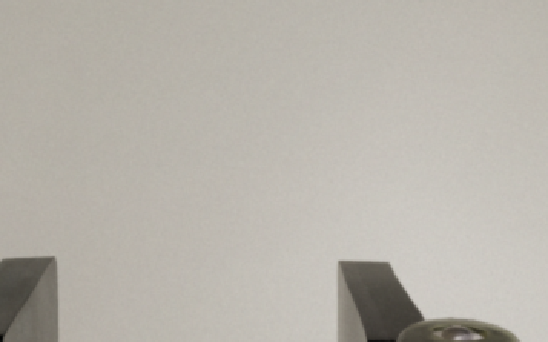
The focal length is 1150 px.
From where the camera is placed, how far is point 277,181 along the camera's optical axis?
26.8 centimetres

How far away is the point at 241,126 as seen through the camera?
273mm

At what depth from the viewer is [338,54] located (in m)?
0.277

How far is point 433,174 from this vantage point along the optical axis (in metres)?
0.265

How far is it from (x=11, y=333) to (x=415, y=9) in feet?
0.577

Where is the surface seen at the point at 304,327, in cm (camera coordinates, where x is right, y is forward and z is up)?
(0.7, 25.7, -3.4)

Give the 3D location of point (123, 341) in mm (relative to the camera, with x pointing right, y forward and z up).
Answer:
(-34, 260, -38)

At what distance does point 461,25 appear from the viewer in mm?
276

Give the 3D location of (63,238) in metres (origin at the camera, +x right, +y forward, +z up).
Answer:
(-0.049, 0.269, -0.016)

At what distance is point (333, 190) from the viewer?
0.873 ft

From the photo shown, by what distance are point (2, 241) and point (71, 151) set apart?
0.088ft

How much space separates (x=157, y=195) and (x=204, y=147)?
0.016 metres

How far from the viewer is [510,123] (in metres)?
0.267

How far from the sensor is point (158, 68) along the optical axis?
28.1 centimetres

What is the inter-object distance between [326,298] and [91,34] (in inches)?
3.49

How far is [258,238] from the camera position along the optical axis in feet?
0.867

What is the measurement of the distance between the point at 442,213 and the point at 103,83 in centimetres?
8.7
